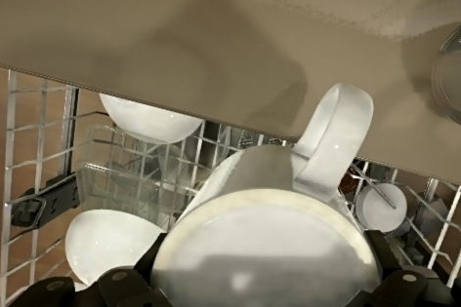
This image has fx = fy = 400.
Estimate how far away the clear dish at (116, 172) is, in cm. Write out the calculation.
Real span ≈ 14.2 cm
Edge pixels: (75, 164), (185, 186)
Span in the image = √((185 - 75)² + (186 - 164)²) = 112 px
Depth = focal length · real span / span in the image = 400 · 14.2 / 112 = 50.7 cm
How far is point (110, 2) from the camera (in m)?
0.25
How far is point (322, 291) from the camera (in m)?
0.14
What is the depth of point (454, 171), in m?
0.28
